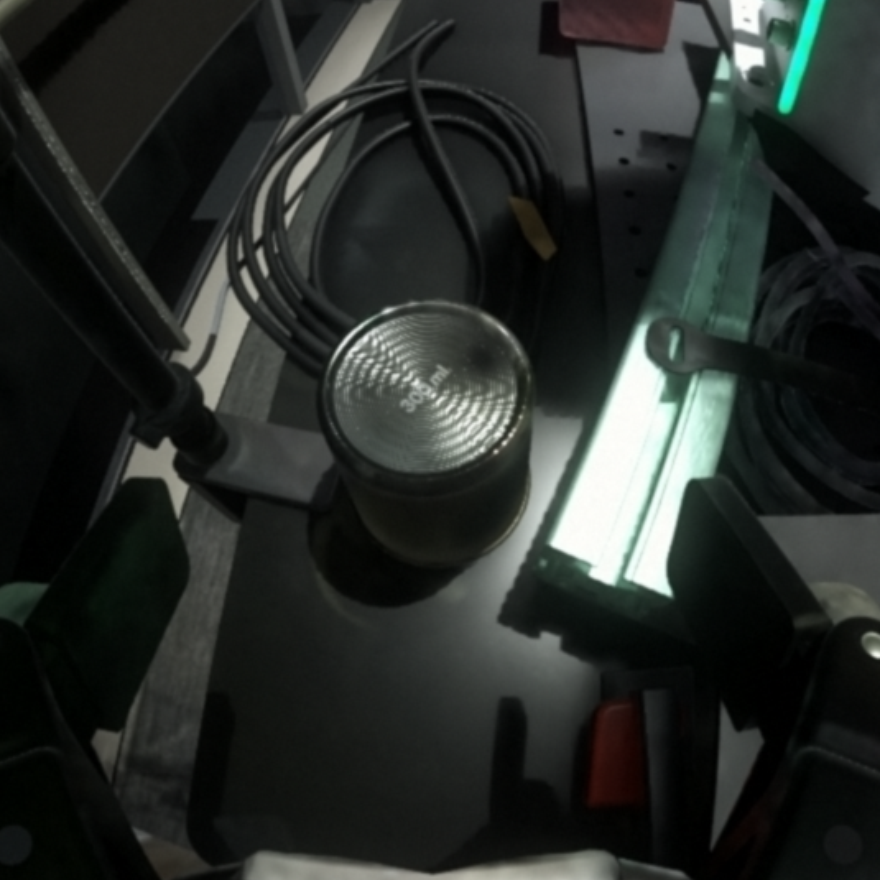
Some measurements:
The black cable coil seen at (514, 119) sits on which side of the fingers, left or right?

right

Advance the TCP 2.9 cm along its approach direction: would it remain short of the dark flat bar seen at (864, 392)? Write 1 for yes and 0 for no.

1

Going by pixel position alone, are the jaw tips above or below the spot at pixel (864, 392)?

below

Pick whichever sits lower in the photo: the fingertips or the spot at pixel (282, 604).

the spot at pixel (282, 604)

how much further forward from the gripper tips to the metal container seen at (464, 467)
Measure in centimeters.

3.3

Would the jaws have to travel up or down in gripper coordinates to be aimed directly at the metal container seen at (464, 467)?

down

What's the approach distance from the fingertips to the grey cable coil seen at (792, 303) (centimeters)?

10.6

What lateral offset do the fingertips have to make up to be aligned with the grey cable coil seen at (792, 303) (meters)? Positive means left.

-0.141

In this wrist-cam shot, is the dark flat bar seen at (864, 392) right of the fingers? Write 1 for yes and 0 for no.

1

